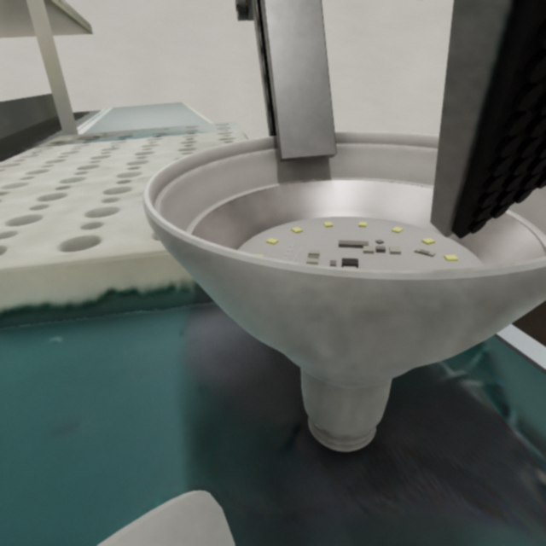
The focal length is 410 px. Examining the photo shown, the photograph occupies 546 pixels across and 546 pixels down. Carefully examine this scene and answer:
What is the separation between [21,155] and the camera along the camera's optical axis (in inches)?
25.30

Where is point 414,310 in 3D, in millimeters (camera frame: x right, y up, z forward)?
(23, -6, 67)

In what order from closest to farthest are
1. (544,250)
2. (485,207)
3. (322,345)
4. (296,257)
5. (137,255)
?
(485,207) → (322,345) → (544,250) → (296,257) → (137,255)

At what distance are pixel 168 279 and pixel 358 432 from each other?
15.7cm

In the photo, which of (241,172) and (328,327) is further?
(241,172)

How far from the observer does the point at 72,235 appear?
0.962 feet

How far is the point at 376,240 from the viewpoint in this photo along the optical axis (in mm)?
142

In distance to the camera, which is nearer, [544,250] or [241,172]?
[544,250]

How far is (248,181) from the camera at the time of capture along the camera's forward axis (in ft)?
0.513

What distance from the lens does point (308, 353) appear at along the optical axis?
0.092 m

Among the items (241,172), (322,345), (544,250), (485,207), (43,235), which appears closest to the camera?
(485,207)

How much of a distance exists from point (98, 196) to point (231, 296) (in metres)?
0.350

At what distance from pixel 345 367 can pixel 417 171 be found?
96 mm

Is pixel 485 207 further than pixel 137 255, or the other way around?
pixel 137 255

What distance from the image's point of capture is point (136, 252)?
25.7 cm

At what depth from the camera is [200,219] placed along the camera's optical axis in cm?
13.2

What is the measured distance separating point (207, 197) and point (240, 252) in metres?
0.076

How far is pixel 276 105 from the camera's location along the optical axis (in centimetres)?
15.1

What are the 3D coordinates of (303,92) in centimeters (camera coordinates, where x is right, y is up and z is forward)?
(1.1, 6.8, 15.2)

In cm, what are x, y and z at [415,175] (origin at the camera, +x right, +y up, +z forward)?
(5.5, 3.8, 15.8)

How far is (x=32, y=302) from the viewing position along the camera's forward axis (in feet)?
0.827

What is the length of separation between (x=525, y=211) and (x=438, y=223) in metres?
0.071
